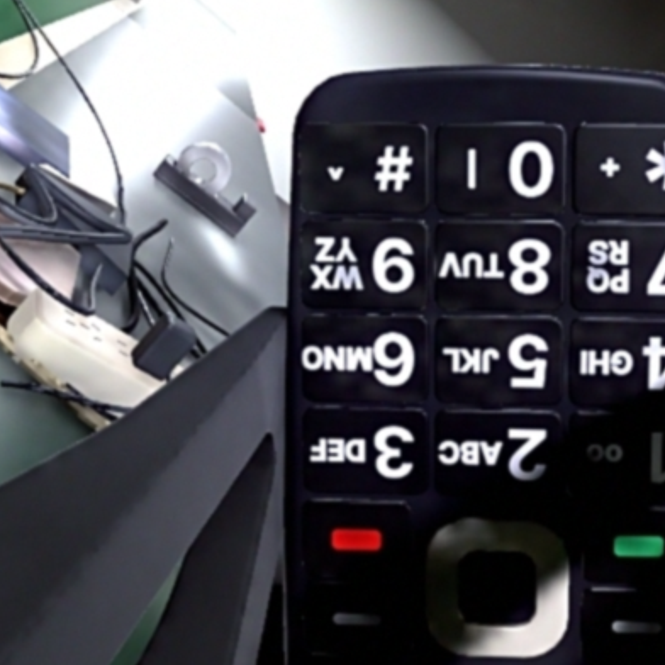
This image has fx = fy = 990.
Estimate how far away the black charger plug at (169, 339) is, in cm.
56.4
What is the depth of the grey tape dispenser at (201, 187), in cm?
115.2
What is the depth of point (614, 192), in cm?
10.4
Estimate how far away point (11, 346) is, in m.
0.550
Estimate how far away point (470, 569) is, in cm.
11.0
